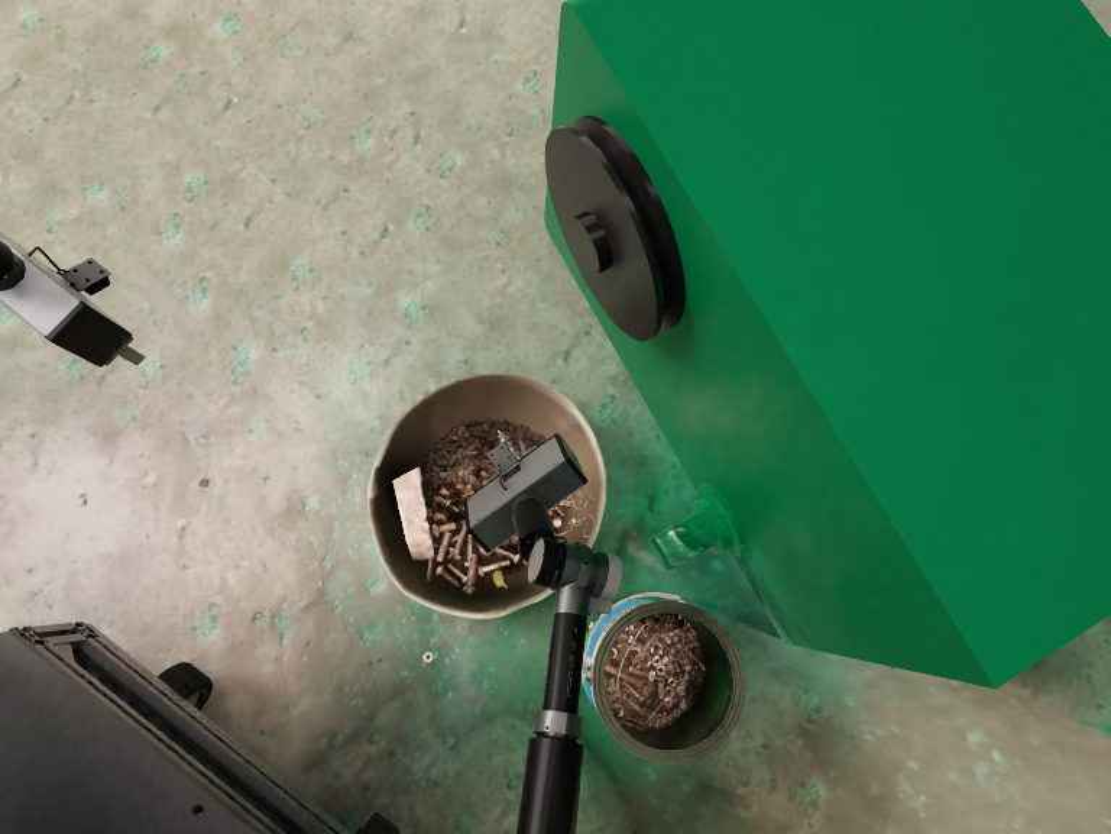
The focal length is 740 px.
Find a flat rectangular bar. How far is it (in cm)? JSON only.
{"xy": [410, 482], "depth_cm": 105.1}
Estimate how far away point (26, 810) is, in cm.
65.9
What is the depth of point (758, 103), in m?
0.595
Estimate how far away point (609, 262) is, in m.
0.711
